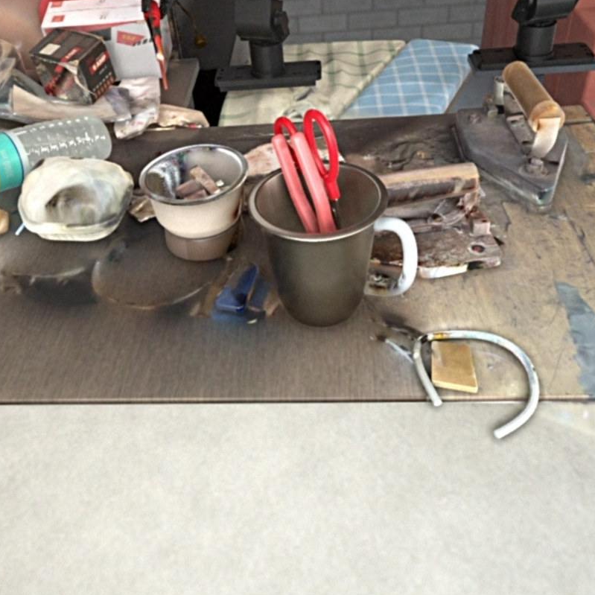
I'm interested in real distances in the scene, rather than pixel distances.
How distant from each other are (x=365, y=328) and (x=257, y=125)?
1.660 feet

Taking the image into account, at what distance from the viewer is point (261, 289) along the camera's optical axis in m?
0.794

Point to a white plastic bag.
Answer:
(65, 202)

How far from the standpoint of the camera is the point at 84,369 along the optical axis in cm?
71.4

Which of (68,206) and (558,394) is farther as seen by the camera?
(68,206)

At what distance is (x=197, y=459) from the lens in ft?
2.055

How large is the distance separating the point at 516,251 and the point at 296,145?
33.1 centimetres

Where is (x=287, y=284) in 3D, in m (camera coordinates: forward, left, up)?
(0.695, 0.011, 0.014)

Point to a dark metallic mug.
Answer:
[324,295]

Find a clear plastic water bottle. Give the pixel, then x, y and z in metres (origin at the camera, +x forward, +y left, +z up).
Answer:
(18, 149), at (0.904, 0.399, 0.212)

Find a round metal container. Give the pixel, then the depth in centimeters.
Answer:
(202, 238), 81.9 centimeters

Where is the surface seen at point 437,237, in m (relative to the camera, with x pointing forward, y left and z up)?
(0.819, -0.172, 0.075)

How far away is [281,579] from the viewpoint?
54.1 cm

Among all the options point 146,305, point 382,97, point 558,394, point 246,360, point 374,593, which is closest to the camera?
point 374,593

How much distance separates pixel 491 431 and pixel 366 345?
0.154 meters

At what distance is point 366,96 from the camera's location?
4.247 ft

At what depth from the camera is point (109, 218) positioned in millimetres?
832

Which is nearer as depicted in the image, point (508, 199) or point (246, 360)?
point (246, 360)

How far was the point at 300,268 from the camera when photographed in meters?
0.663

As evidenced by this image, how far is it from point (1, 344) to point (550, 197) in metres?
0.705

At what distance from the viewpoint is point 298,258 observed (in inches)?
25.70

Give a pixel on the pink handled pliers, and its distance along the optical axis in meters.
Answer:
[326,215], 0.686 meters
